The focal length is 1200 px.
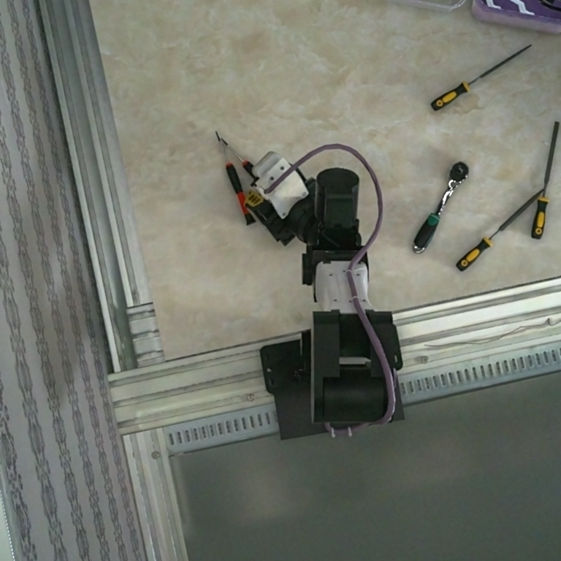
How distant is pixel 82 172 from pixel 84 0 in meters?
0.255

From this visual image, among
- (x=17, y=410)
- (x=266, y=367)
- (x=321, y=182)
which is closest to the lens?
(x=17, y=410)

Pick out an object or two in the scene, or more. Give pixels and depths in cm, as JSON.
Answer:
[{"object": "green handled ratchet wrench", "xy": [462, 168], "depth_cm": 174.0}, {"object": "red black screwdriver", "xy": [239, 188], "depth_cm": 174.5}, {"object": "yellow black flat file", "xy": [535, 226], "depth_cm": 174.6}]

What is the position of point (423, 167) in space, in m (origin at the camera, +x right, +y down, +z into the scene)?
(0.209, -0.165, 1.764)

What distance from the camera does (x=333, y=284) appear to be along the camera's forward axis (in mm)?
1456

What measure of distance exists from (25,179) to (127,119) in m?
0.392

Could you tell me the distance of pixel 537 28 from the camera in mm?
1761

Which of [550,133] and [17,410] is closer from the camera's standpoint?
[17,410]

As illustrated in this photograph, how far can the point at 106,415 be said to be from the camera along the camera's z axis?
5.399 ft

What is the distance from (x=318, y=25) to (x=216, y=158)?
0.248 metres

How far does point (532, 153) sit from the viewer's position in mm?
1767

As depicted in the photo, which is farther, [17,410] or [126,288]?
[126,288]

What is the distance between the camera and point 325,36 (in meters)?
1.774

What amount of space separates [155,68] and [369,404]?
68.4 cm

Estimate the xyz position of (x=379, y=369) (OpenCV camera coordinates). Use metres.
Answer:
(0.110, 0.098, 1.336)

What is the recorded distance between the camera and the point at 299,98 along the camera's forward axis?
5.799 feet

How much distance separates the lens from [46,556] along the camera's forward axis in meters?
1.063

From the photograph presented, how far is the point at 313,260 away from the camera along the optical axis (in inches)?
61.45
